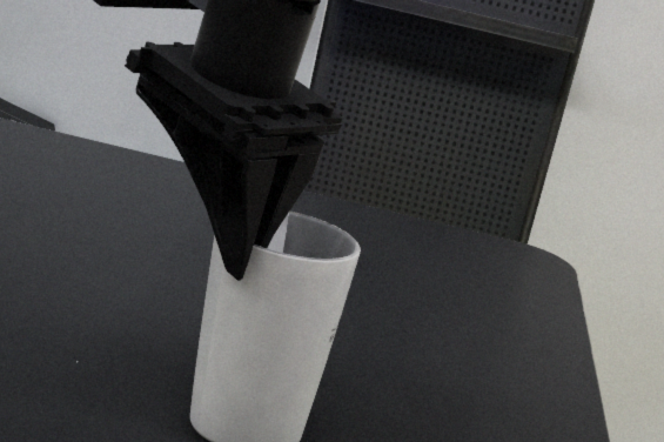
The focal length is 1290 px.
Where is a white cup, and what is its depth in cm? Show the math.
Position in the image: (237, 387)
Opposite edges: (203, 313), (330, 351)
Span in the image = √((330 − 203)² + (351 − 313)²) = 133 px
Real span ≈ 7.7 cm
Depth = focal length × real span ÷ span in the image = 1290 × 7.7 ÷ 133 = 74.7 cm
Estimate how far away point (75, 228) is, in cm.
103.9
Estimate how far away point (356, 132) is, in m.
1.653
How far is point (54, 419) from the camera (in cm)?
74.9
